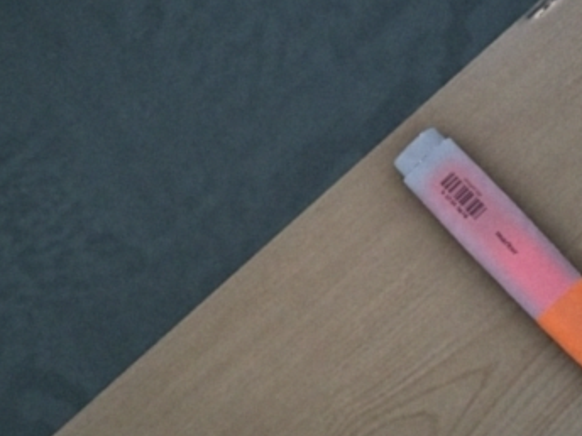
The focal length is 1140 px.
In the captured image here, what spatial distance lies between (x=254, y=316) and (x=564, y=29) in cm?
17.3

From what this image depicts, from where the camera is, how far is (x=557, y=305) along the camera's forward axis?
43.3 cm

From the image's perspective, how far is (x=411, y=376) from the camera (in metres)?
0.45

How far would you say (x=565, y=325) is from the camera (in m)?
0.43

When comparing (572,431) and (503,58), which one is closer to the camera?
(572,431)

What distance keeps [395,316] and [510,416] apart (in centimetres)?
6.0

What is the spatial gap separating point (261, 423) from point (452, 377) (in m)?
0.08

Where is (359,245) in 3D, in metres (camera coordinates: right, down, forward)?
(0.028, 0.011, 0.465)

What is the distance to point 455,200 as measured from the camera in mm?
445

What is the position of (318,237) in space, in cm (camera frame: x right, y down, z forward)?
(1.1, 0.8, 46.8)

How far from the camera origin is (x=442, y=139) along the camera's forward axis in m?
0.45

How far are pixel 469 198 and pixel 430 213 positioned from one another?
2.3cm

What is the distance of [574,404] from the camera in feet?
1.45

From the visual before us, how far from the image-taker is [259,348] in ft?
1.53

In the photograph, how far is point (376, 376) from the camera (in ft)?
1.50
